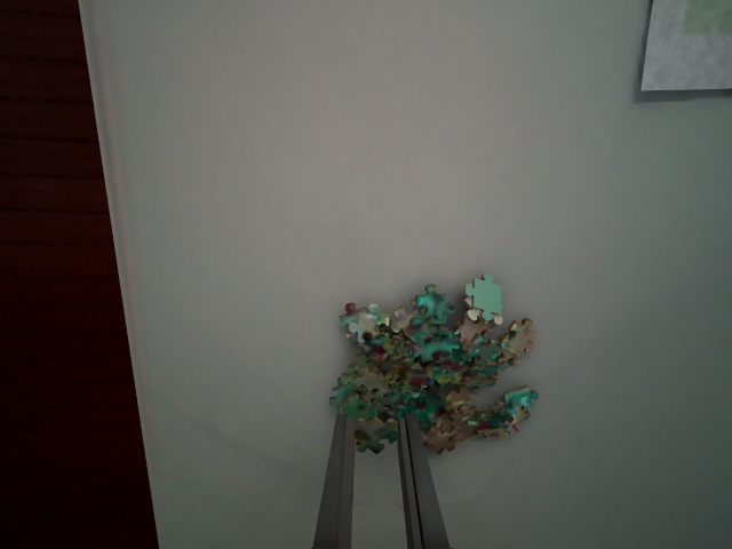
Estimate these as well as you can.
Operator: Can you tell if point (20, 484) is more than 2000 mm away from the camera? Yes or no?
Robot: No
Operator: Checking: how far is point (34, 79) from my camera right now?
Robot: Around 699 mm.
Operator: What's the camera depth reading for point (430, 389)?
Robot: It's roughly 140 mm from the lens.
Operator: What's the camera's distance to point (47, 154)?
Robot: The depth is 744 mm.
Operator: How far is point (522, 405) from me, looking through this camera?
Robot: 147 mm, roughly.
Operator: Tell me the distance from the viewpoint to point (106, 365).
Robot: 914 mm.
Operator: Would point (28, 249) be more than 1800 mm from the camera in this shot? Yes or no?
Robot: No
